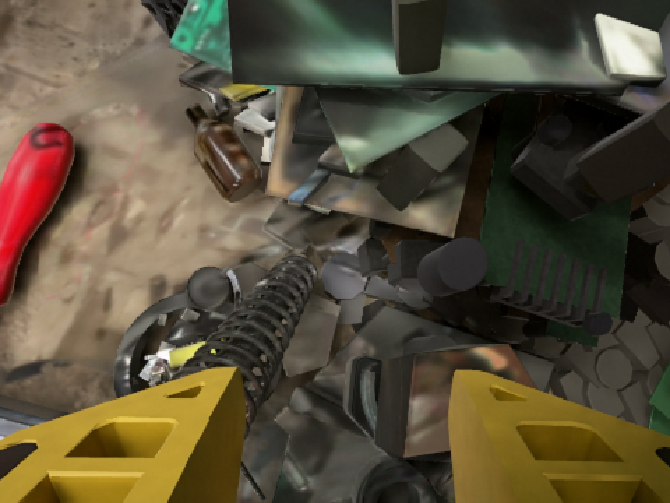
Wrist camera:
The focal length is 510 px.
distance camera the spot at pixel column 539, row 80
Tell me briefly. Approximately 6.5 inches.
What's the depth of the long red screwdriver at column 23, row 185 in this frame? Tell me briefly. Estimated at 10.9 inches.
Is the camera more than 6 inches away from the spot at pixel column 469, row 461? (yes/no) No
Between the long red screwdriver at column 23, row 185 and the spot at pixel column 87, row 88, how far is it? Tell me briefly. Around 3.2 inches.
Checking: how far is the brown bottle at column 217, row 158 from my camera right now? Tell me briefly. Somewhere near 11.7 inches.
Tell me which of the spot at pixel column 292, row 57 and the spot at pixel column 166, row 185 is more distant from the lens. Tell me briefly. Looks like the spot at pixel column 166, row 185.
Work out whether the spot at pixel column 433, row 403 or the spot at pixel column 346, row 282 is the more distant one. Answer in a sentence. The spot at pixel column 346, row 282 is further away.
